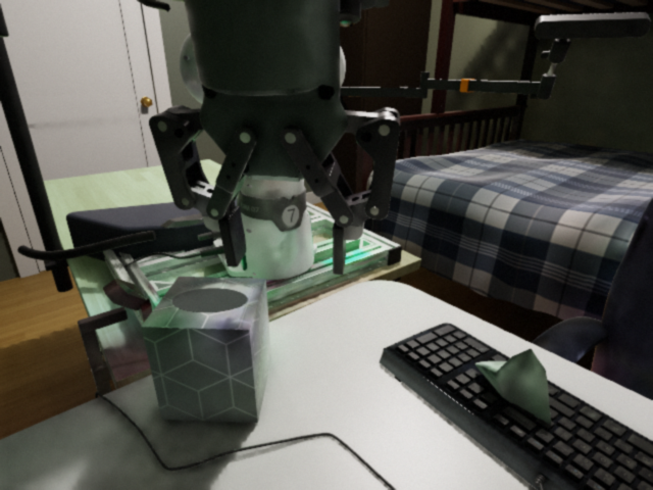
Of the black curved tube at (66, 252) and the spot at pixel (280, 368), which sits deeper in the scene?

the black curved tube at (66, 252)

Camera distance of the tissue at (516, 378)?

0.459 m

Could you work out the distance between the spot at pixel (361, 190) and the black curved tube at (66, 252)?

1.401 m

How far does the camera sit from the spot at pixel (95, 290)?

0.734 m

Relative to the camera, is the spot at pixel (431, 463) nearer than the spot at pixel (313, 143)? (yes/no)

no

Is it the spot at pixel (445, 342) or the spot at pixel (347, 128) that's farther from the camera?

the spot at pixel (445, 342)

